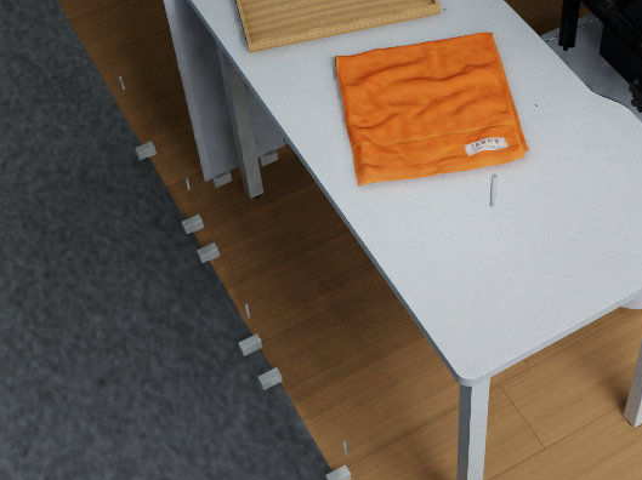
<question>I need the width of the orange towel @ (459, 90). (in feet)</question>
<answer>around 1.1 ft</answer>
